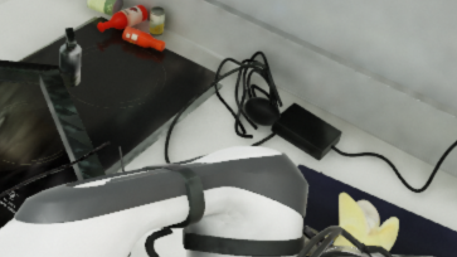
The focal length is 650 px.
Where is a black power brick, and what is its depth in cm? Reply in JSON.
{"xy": [315, 144], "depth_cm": 101.2}
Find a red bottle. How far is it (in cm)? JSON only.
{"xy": [140, 15], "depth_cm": 125.0}
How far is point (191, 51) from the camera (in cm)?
121.9
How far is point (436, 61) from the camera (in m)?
0.978
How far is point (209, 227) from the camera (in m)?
0.505
